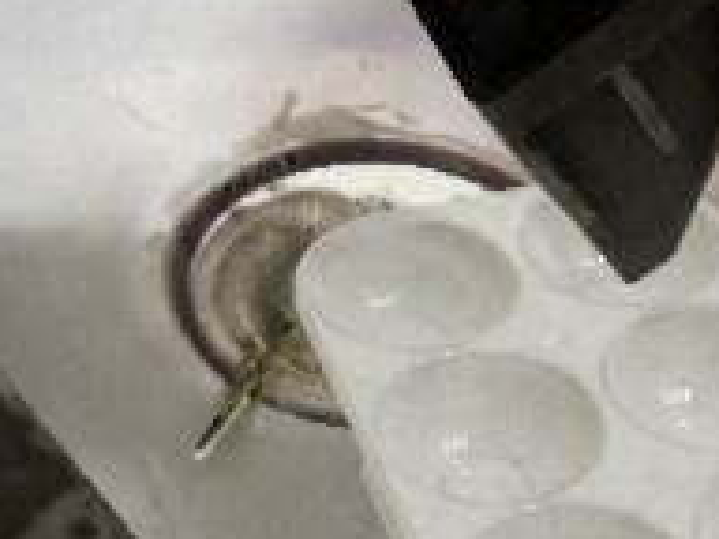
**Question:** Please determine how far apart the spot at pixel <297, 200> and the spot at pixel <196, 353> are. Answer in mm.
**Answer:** 61

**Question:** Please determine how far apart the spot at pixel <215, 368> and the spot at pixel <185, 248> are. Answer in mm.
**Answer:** 42

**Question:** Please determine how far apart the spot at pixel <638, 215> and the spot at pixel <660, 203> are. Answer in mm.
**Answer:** 5

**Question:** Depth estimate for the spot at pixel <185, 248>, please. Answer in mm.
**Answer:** 569

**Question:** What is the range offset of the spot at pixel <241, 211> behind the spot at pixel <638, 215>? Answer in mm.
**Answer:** 121

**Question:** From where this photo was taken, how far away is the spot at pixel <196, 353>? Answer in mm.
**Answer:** 540

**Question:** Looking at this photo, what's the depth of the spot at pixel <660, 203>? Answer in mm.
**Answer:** 456

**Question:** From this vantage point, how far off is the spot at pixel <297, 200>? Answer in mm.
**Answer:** 583

